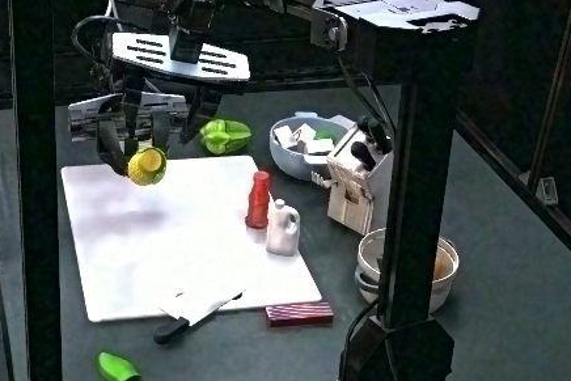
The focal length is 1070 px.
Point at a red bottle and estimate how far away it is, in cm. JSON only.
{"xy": [256, 221], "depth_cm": 138.1}
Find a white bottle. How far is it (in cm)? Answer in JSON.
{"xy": [287, 232], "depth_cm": 132.0}
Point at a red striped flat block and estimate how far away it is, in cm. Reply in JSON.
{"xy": [271, 316], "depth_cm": 122.6}
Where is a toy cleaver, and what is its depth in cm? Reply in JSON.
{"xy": [211, 300], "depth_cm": 125.4}
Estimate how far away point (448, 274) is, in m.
1.280
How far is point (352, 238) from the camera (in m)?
1.390
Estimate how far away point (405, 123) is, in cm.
81.3
